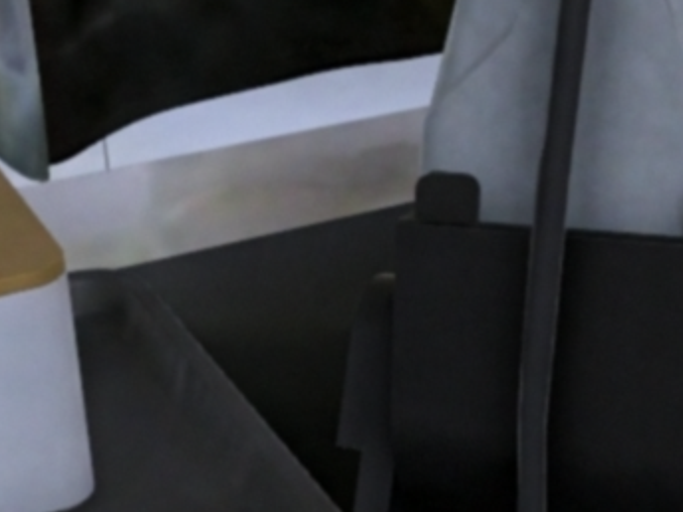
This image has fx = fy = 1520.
From this vantage point, how far off is point [608, 60]? -> 27.0 centimeters
Has point [46, 274] got more than 21 centimeters of space between it and the camera? Answer yes or no. -> Yes
How far is point [608, 60] away from point [175, 395]? -> 32.7 centimeters
Which one's nearer, point [175, 395] or point [590, 58]? -> Point [590, 58]
Checking: how far is point [6, 245] from my camera right now? -> 48.5 centimeters
